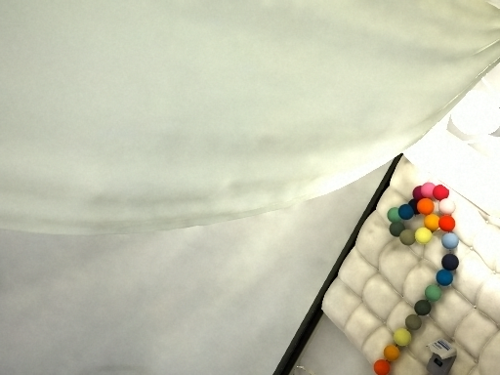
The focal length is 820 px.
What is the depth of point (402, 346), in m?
1.445
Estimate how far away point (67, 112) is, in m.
0.732
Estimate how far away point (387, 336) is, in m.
1.460
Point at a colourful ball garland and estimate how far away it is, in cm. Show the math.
Location: (426, 206)
Edges: (419, 185), (424, 243)
Span in pixels = sqrt((424 - 419)^2 + (243 - 185)^2) = 58 px
Physical span: about 10.3 cm
Distance from the camera = focal length * physical span / span in pixels = 820 * 10.3 / 58 = 145.6 cm
